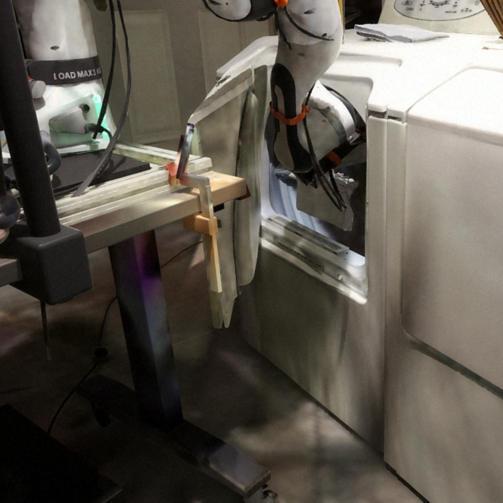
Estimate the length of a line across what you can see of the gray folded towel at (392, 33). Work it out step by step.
Physical size ~ 23.1 cm
Endpoints: (356, 32), (448, 35)
Size in the image = sqrt((448 - 356)**2 + (35 - 32)**2) = 92 px
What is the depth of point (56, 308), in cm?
218.5
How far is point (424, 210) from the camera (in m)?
1.089
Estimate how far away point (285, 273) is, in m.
1.596
